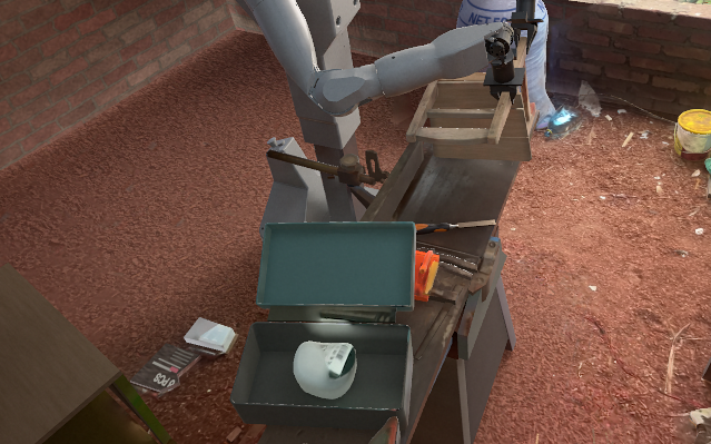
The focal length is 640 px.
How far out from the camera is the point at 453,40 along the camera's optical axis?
1.590m

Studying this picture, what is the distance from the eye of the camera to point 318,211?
2624mm

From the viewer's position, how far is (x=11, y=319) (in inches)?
80.22

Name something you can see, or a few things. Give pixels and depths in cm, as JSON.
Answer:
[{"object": "teal toolbox", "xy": [309, 275], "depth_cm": 167.7}]

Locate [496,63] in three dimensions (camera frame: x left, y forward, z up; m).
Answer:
(-0.362, 1.634, 0.405)

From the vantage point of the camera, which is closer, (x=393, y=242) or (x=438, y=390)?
(x=393, y=242)

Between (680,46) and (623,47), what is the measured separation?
10.15 inches

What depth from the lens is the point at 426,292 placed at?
1.665m

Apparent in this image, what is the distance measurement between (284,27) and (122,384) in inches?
43.81

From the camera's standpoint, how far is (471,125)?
6.371 ft

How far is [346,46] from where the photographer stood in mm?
2118

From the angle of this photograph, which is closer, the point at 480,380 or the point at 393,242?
the point at 393,242

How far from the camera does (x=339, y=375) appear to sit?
1.492 metres

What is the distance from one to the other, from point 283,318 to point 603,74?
2.463 meters

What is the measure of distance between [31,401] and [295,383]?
0.798 meters

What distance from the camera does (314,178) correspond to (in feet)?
8.567

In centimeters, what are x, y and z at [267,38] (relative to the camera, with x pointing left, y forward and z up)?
(22.5, 165.2, 47.1)

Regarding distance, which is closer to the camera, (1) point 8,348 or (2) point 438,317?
(2) point 438,317
